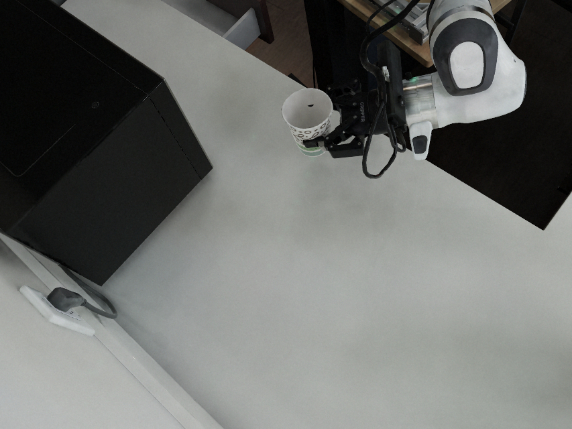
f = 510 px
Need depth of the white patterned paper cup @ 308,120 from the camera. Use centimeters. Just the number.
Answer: 93.0
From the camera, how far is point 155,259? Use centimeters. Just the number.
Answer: 95.9
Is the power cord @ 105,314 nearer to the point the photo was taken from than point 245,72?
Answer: Yes
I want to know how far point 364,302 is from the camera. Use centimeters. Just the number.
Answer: 87.2
